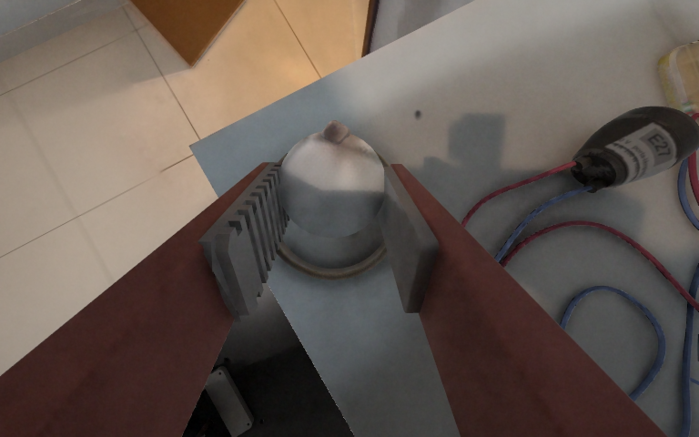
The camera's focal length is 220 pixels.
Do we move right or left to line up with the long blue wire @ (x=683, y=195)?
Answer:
right
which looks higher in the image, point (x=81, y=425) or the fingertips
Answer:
the fingertips
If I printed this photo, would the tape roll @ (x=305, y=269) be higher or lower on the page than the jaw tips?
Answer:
lower
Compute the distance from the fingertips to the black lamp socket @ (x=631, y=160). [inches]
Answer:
6.6 inches
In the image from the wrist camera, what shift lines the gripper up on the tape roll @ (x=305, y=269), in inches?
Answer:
0.7 inches to the left; 2.3 inches down
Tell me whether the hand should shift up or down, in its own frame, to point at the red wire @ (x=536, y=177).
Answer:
down
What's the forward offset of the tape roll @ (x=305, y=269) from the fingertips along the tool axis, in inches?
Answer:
1.0 inches
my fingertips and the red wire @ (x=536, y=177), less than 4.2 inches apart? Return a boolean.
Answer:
false
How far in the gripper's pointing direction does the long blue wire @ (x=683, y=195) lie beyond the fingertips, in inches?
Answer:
2.4 inches
